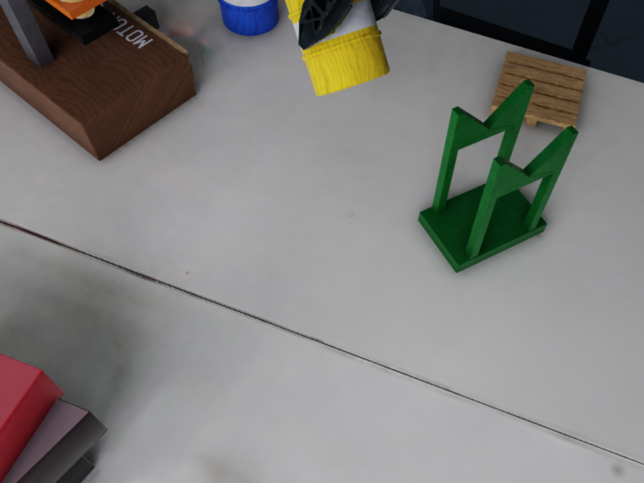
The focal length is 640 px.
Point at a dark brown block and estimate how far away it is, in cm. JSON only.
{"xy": [39, 36], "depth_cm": 54.9}
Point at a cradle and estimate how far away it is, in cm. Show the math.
Location: (477, 225)
Edges: (464, 269), (529, 79)
Size in pixels = √((529 - 464)² + (269 - 79)²) = 201 px
Real size ≈ 15.5 cm
Depth = focal length · real size / size in pixels = 640 · 15.5 / 201 = 49.4 cm
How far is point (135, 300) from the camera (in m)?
0.512
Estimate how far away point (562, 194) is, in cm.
58.6
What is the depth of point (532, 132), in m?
0.623
